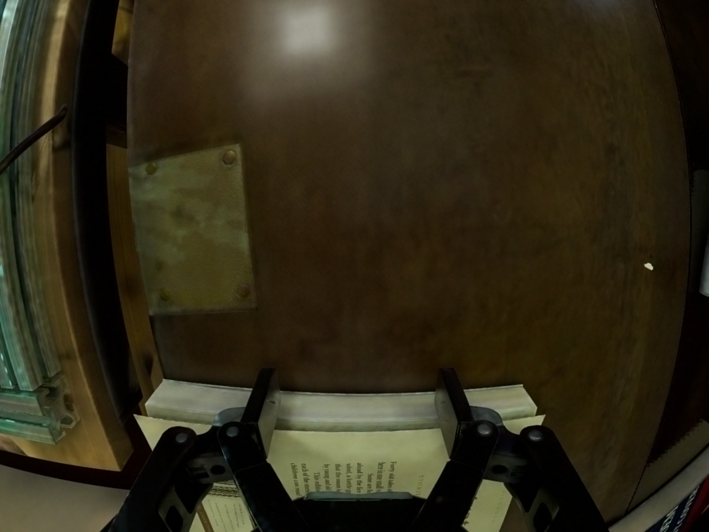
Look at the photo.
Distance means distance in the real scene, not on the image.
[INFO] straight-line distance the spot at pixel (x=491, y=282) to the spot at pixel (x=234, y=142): 140 mm
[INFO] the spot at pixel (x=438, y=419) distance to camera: 145 mm
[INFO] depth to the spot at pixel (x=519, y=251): 161 mm
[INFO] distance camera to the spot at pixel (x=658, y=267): 161 mm
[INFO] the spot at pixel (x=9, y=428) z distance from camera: 149 mm
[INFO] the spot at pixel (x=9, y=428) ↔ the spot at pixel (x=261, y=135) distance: 269 mm
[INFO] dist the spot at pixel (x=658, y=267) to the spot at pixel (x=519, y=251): 103 mm
